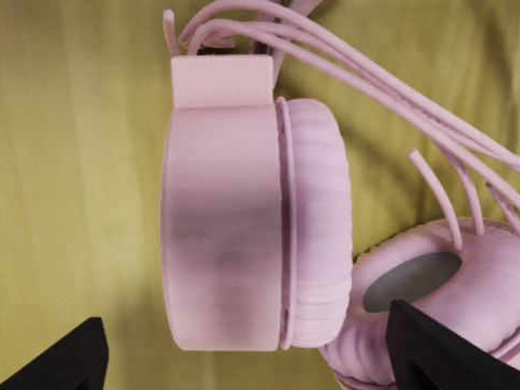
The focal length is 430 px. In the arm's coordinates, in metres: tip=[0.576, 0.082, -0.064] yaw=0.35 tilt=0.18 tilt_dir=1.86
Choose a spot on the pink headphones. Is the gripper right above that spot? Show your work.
Pink headphones: pixel (275, 176)
Where the gripper would land: (246, 313)
Offset right in the image ≈ 0.008 m
Offset up in the image ≈ 0.037 m
Image right, in the arm's axes = (cos(yaw), sin(yaw)) = (cos(0.35), sin(0.35)) = (0.939, 0.343)
Image up, in the arm's axes = (-sin(yaw), cos(yaw)) = (-0.343, 0.939)
Move = offset right × image right + offset up × image up = 0.008 × (0.939, 0.343) + 0.037 × (-0.343, 0.939) = (-0.005, 0.037) m
Goal = tip + move = (0.576, 0.082) + (-0.005, 0.037) = (0.571, 0.119) m
Length of the move = √((-0.005)² + 0.037²) = 0.037 m
Lined up (within 0.02 m)? 0.037 ≥ 0.02, so no
